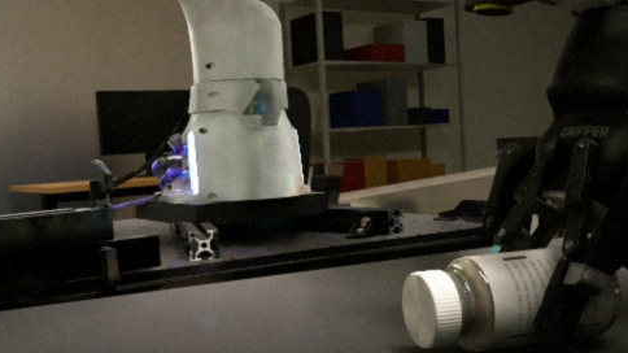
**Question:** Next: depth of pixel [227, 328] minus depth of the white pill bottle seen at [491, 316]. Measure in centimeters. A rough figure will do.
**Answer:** The gap is 11 cm.

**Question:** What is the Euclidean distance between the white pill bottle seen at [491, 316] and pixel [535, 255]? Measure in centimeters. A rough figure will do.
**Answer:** My estimate is 5 cm.

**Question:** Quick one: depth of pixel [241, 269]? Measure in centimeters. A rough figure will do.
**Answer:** The depth is 78 cm.

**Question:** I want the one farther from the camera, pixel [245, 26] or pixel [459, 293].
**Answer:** My answer is pixel [245, 26].

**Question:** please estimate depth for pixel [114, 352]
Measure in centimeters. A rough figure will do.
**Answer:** About 46 cm from the camera.

